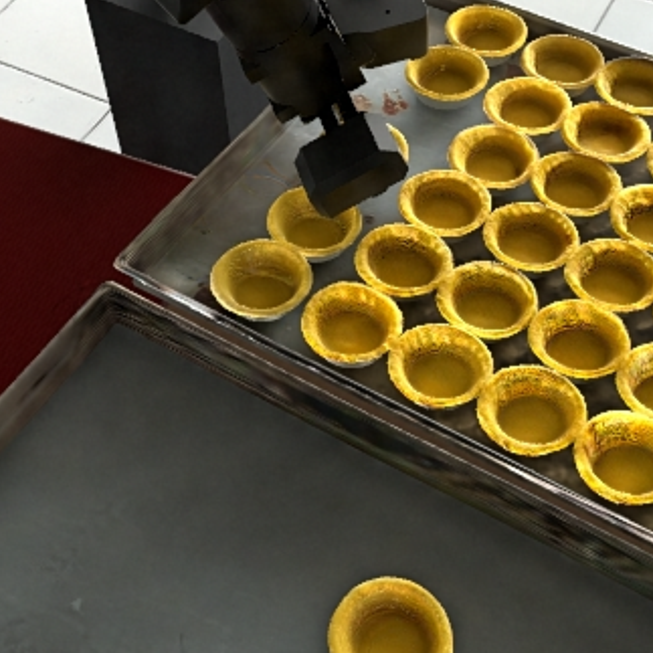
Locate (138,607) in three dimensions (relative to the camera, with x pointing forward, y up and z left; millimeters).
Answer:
(625, -157, 105)

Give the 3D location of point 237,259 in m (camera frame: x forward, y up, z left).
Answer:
(0.742, 0.044, 0.059)

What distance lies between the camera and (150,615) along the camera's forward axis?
0.62 meters

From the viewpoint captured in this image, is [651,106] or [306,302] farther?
[651,106]

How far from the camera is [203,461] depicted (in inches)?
26.66

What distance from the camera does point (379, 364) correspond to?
2.322 ft

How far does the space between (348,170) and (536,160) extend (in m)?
0.20

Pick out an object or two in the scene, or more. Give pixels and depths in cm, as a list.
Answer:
- yellow tart shell [393, 643]: 60.5 cm

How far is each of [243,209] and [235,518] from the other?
239 mm

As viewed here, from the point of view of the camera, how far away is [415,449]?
0.66 meters

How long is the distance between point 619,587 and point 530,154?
32.2 cm

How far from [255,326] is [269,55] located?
17.6cm

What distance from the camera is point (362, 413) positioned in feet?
2.19

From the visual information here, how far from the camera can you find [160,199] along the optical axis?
930 millimetres

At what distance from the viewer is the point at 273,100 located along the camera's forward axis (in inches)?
27.55

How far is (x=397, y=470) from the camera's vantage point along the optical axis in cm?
67.1

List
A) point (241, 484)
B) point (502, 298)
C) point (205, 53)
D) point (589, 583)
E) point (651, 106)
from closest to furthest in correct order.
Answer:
point (589, 583) < point (241, 484) < point (502, 298) < point (651, 106) < point (205, 53)

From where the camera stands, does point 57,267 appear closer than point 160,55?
Yes
